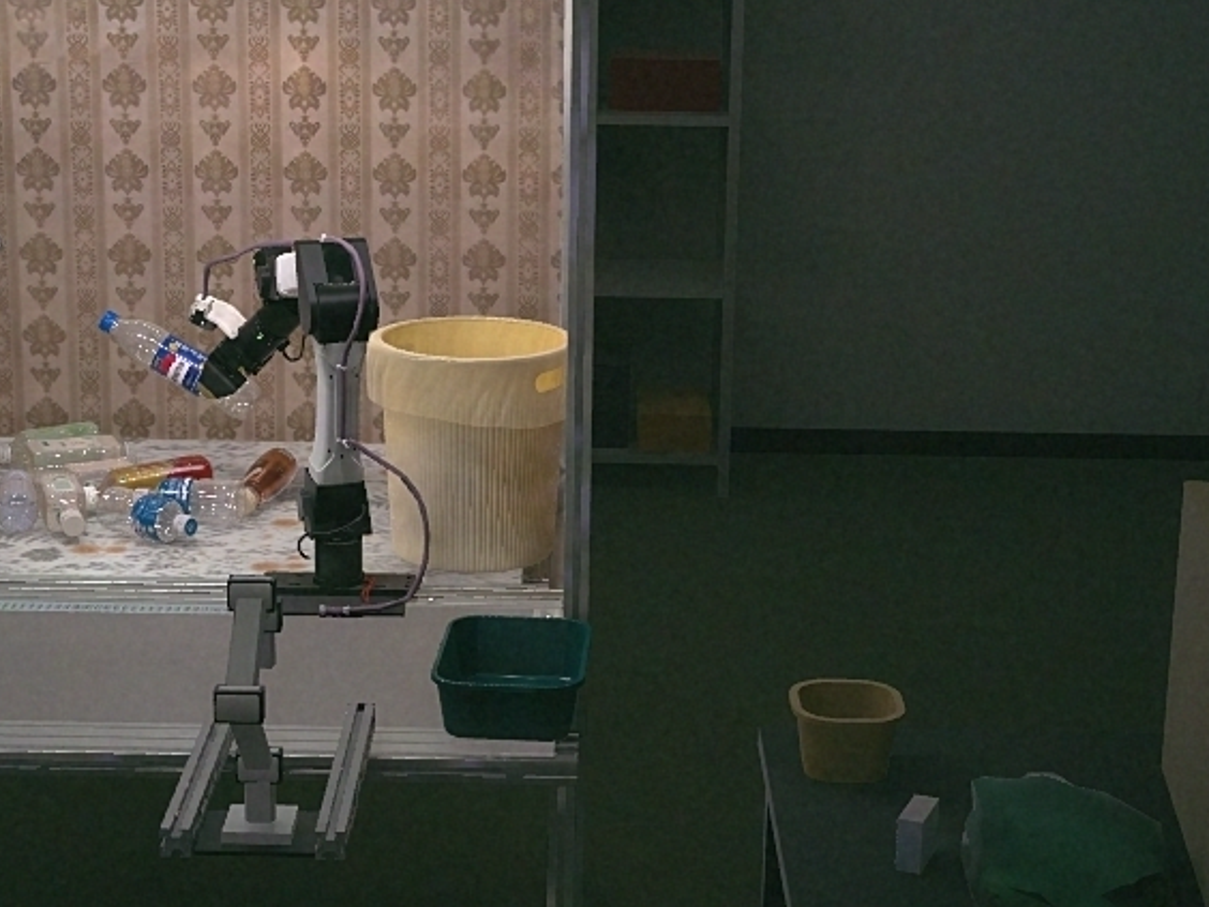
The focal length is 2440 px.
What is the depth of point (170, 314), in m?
3.906
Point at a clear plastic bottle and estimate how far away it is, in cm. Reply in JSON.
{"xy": [159, 342], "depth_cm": 343.0}
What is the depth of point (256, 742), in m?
2.341
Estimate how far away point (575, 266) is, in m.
2.787
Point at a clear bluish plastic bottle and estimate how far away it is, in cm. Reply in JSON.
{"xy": [16, 498], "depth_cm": 339.5}
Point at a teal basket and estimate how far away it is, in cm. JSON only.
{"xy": [534, 674], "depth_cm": 287.9}
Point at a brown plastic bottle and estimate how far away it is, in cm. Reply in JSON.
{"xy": [271, 468], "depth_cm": 357.2}
